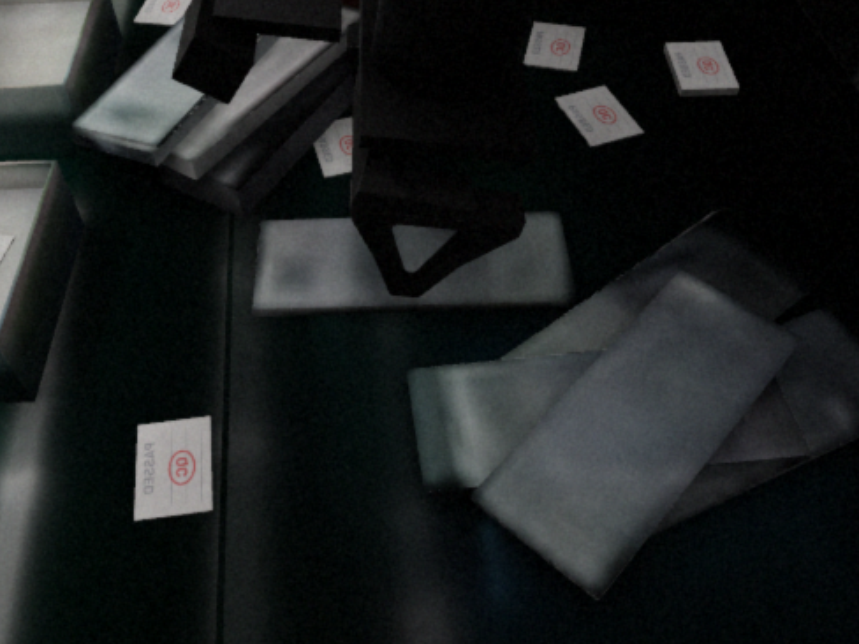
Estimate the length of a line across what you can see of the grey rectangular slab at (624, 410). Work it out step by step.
Actual size ≈ 5.9 cm
Endpoints: (581, 376), (700, 469)
Apparent size = √((700 - 581)² + (469 - 376)²) = 151 px
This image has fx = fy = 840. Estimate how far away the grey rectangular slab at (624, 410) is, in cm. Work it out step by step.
Distance = focal length × actual size / apparent size = 840 × 5.9 / 151 = 32.8 cm
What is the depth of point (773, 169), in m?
0.459
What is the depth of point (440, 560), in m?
0.336
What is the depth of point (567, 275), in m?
0.415
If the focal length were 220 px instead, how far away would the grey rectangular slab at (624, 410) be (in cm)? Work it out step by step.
Distance = focal length × actual size / apparent size = 220 × 5.9 / 151 = 8.6 cm
